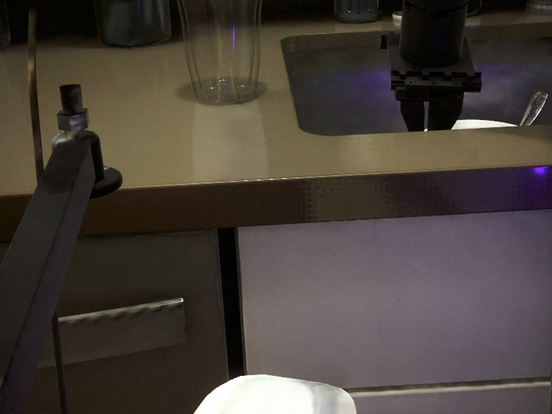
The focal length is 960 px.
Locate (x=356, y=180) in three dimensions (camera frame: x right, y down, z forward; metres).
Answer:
(0.064, -0.021, 0.759)

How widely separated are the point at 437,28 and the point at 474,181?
15.3 cm

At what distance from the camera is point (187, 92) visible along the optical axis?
988 millimetres

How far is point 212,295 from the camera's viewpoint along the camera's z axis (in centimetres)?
80.7

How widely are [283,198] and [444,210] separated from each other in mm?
131

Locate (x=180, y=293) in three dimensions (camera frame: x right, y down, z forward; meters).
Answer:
(-0.080, 0.073, 0.805)

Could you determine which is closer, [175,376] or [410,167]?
[410,167]

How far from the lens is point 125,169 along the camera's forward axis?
0.788 metres

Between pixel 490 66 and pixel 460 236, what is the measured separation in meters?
0.513

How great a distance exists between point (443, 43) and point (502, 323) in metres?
0.250

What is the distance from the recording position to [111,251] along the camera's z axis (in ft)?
2.581

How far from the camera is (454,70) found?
0.853 m

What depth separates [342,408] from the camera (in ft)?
1.011

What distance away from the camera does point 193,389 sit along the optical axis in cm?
84.2

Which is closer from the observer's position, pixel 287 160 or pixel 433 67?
pixel 287 160

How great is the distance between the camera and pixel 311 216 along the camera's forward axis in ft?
2.525

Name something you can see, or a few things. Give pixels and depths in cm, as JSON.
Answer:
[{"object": "metal spoon", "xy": [532, 106], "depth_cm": 122.9}]
